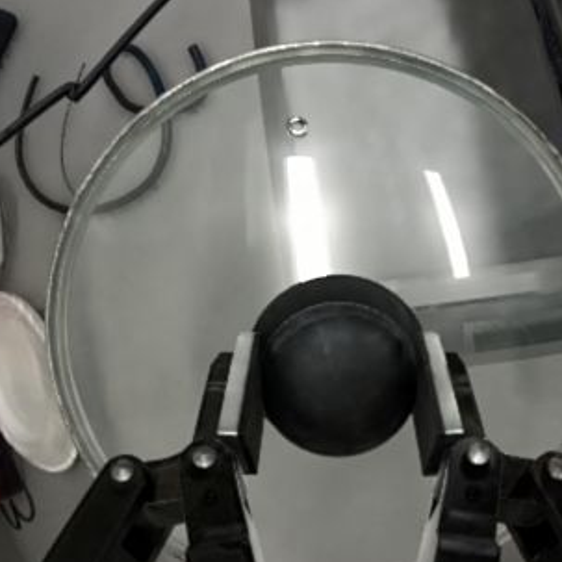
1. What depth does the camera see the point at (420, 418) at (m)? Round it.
0.11 meters
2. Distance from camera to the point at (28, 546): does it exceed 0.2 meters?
yes
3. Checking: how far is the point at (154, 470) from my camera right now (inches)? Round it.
4 inches
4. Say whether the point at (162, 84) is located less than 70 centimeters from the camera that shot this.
yes
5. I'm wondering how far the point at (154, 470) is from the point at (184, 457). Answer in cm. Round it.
1 centimeter
